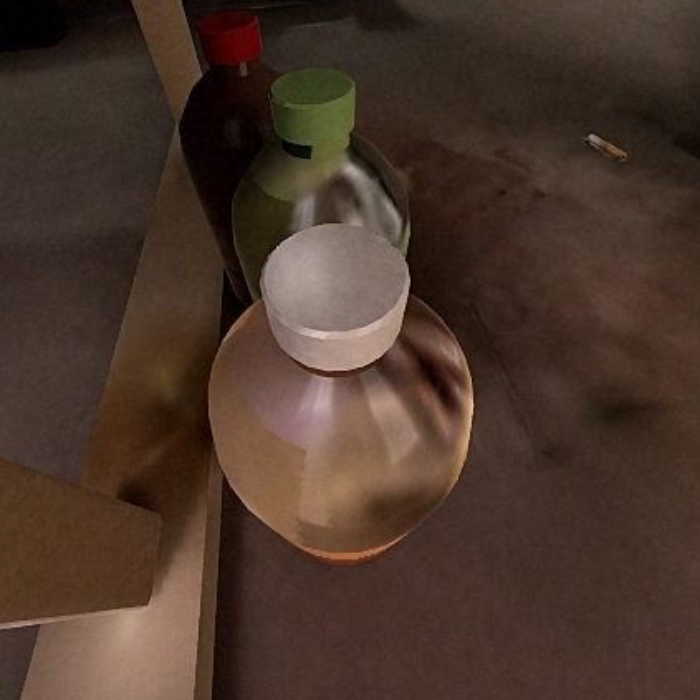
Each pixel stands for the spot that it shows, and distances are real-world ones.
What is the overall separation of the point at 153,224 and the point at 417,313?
0.326 metres

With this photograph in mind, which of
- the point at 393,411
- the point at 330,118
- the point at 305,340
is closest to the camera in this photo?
the point at 305,340

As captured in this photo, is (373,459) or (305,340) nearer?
(305,340)

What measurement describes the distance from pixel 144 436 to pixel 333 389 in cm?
20.0

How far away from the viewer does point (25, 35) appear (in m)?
0.590

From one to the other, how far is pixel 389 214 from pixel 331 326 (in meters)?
0.093

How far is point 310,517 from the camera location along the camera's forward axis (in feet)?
0.319

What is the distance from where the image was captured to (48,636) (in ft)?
0.634

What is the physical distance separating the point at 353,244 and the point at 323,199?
0.062m

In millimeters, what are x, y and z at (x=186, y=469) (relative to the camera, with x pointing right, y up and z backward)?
(-98, -67, -228)

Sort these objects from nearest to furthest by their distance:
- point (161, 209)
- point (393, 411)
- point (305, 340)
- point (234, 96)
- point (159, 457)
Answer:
1. point (305, 340)
2. point (393, 411)
3. point (234, 96)
4. point (159, 457)
5. point (161, 209)

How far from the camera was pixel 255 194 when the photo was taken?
0.136m

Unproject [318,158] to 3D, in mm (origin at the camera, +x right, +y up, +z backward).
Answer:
(-12, 72, -126)

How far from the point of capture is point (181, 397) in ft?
0.814

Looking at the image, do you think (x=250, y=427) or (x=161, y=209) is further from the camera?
(x=161, y=209)

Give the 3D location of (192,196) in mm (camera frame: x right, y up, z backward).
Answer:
(-163, 160, -347)

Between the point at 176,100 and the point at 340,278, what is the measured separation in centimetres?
43.4

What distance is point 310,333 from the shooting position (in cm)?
6.8

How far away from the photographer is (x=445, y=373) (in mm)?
101

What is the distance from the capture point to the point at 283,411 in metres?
0.089

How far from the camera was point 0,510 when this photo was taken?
10.7 centimetres
